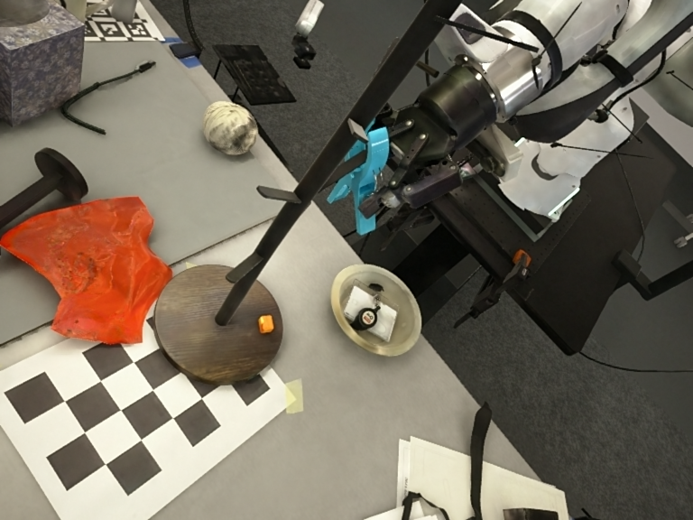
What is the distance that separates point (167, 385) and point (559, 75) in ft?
1.828

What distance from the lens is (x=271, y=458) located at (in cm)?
61.4

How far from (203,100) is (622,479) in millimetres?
2022

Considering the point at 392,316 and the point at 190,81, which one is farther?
the point at 190,81

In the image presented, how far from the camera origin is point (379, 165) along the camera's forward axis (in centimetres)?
50.4

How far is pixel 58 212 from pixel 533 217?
819 mm

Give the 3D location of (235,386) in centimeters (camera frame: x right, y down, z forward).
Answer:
(-14.1, 16.0, 63.9)

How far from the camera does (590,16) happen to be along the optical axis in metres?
0.498

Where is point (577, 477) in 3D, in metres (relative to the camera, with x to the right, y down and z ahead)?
(0.839, 0.790, 1.842)

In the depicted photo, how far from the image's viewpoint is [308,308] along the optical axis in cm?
76.0

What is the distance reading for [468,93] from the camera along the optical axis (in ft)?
1.666

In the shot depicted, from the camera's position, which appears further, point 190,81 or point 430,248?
point 430,248

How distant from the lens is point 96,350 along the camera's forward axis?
58.4 centimetres

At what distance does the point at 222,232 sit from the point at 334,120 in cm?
168.5

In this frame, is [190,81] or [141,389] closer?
[141,389]

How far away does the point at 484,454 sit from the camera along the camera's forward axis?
2.514 ft

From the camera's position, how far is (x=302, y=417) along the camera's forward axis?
66.2 centimetres
